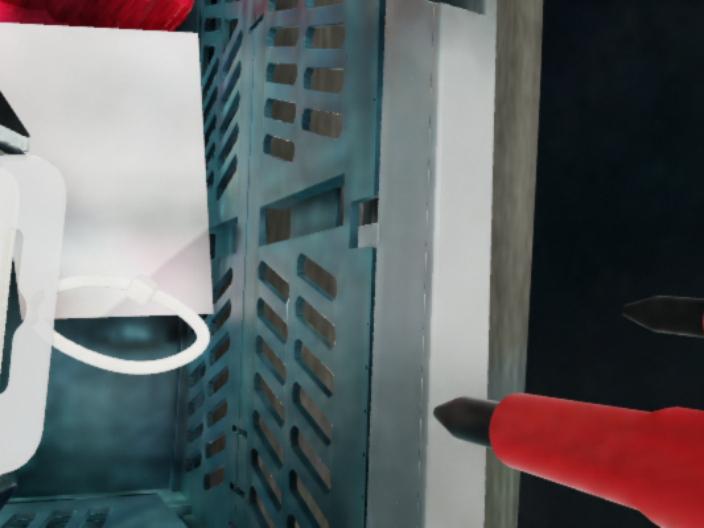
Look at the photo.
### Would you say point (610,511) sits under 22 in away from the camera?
Yes

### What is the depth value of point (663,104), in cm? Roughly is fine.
Maybe 24 cm.

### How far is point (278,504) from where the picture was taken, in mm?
Looks like 145 mm.

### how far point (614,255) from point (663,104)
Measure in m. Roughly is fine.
Somewhere around 0.05 m.

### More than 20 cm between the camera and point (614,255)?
Yes

